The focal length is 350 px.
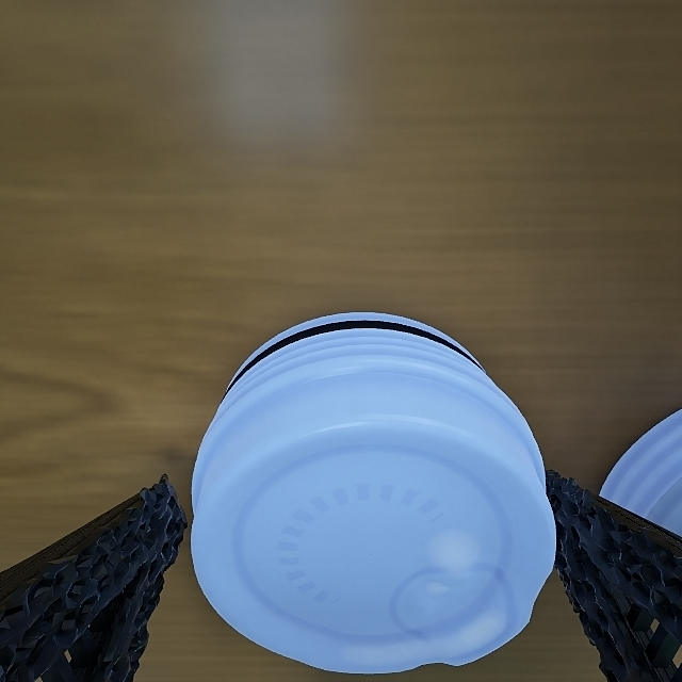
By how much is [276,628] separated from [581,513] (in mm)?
72

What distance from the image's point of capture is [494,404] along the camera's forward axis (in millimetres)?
68

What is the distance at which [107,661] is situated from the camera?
0.205ft

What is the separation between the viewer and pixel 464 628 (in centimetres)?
7.7

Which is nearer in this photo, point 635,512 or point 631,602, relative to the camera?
point 631,602

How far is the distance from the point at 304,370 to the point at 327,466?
18mm

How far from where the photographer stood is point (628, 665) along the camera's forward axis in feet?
0.206

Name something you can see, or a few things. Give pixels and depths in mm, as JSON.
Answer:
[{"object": "white lid", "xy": [345, 456], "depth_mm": 63}]

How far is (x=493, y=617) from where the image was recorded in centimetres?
7.4

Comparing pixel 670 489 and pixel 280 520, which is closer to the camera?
pixel 280 520

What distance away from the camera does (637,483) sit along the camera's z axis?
98 mm

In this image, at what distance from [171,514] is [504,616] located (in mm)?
76

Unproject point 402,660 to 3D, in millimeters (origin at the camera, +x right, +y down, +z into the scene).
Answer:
(14, 73, 81)

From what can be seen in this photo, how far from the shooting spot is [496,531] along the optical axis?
0.069m

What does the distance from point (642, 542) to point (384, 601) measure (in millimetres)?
51

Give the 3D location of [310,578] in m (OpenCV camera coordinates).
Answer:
(-0.007, 0.051, 0.075)

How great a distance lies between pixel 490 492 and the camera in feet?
0.216
